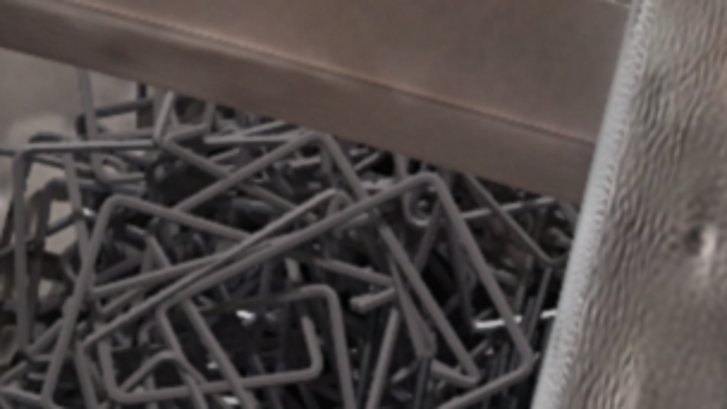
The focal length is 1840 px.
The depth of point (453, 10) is 34.1 centimetres.
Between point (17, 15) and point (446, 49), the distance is 8.4 centimetres.
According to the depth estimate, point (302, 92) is 35.6 centimetres from the camera.
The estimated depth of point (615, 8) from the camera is 34.3 centimetres.
